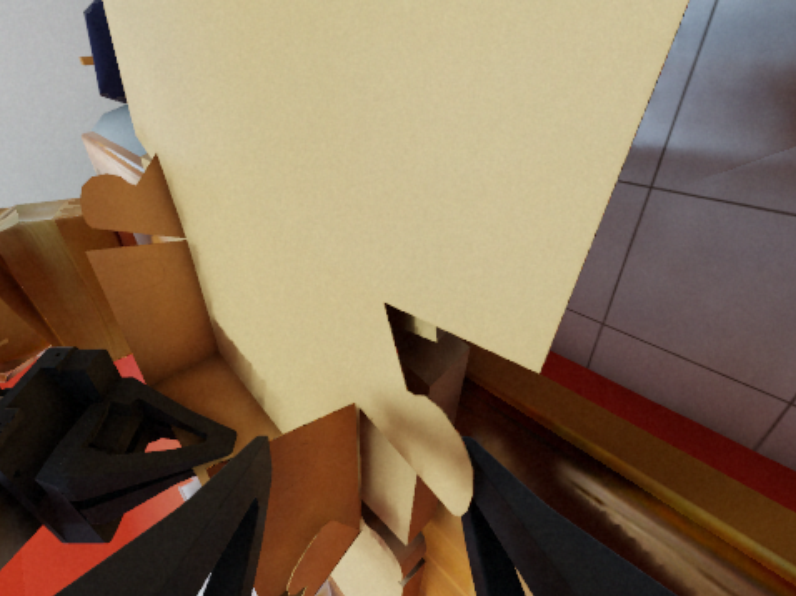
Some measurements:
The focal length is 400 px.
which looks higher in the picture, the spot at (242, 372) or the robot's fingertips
the spot at (242, 372)
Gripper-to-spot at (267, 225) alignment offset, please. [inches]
left: 1.3, then up: 1.9
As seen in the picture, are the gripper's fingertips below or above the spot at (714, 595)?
above
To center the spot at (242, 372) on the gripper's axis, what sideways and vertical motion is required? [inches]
left: 3.0, then down: 2.5
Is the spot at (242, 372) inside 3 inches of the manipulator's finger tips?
nope
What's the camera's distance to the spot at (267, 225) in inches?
5.3
